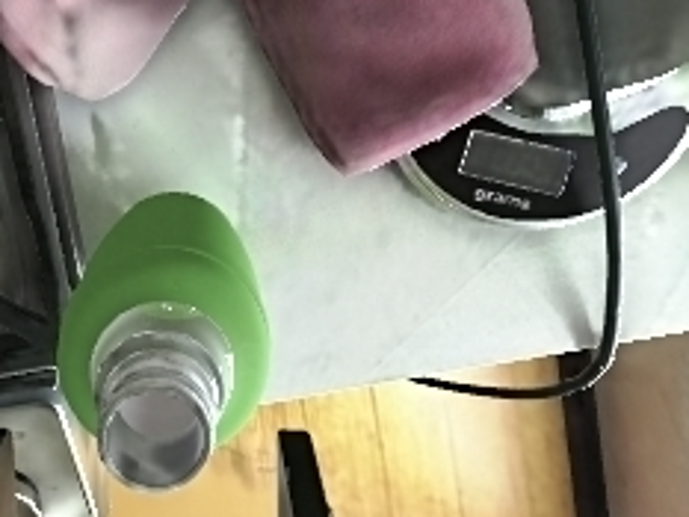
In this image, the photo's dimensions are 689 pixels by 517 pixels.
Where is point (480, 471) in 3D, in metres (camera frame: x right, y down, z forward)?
(0.243, 0.408, 1.462)

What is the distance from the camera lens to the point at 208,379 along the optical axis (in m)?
0.168

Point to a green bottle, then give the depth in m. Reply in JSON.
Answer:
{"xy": [134, 347], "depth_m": 0.167}

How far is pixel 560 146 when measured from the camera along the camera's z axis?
13.86 inches

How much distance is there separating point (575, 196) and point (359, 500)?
1176 millimetres

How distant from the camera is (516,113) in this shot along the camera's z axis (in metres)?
0.336

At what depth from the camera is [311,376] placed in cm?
37.4

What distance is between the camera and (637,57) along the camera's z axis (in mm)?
340

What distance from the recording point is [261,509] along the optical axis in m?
1.378

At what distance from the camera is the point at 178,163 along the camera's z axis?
0.334m

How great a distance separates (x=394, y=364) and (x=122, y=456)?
0.239m

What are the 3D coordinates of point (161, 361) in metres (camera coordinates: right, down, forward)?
(-0.045, 0.025, 0.160)

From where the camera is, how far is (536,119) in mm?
338
